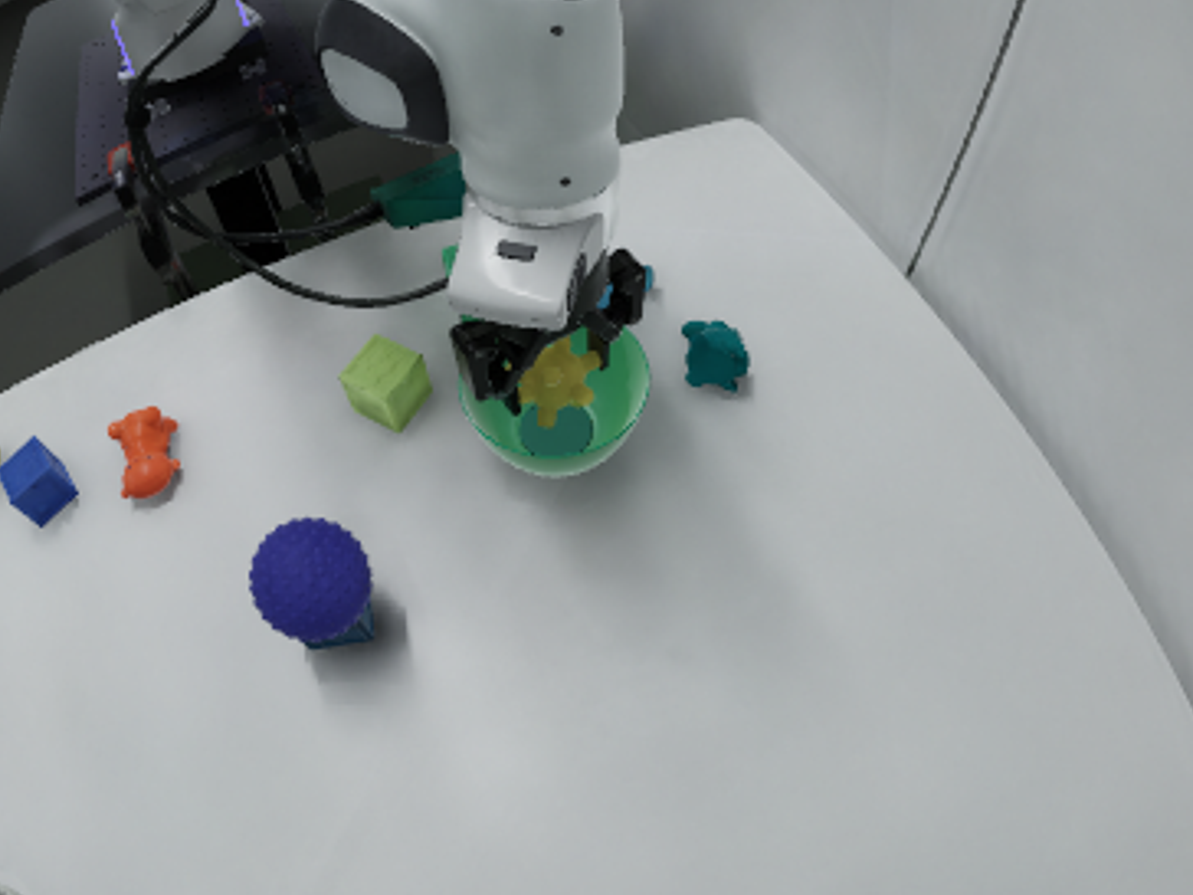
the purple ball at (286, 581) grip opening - 8.0 cm
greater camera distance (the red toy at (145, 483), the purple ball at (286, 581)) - the red toy
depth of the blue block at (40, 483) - 60.1 cm
